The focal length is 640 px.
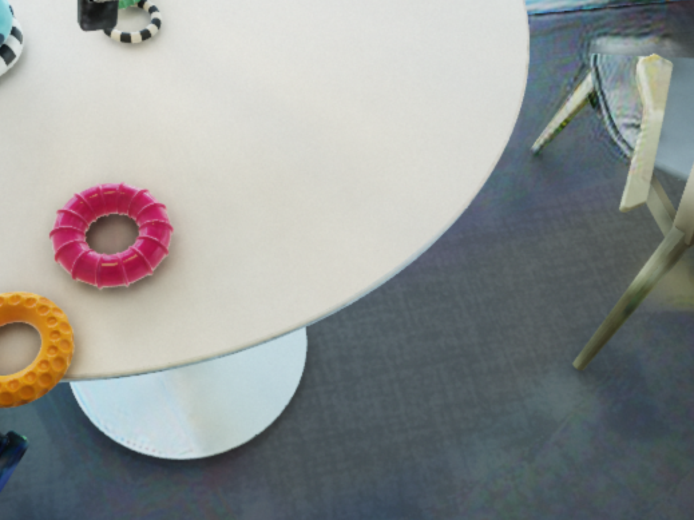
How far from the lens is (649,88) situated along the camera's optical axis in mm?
1525

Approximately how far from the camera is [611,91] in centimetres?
169.9

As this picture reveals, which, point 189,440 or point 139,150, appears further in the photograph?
point 189,440

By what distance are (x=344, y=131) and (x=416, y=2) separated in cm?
20.4

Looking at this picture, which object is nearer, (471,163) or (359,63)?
(471,163)

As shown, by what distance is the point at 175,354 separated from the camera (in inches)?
18.70

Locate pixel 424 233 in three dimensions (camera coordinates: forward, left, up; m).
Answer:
(0.563, -0.067, 0.023)

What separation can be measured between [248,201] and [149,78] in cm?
16.9

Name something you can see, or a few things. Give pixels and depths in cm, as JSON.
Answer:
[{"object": "pink ring", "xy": [72, 241], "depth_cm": 47.8}, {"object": "orange ring", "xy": [43, 369], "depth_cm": 43.2}]

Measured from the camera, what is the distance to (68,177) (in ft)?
1.767

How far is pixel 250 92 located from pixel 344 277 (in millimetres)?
214

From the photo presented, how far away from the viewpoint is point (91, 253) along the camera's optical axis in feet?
1.572

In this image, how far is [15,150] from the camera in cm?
54.4

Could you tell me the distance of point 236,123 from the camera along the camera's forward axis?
0.593 metres

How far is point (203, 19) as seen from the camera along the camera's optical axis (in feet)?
2.145

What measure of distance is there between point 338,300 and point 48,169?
277 millimetres

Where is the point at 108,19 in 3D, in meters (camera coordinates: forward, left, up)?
(0.368, 0.139, 0.140)
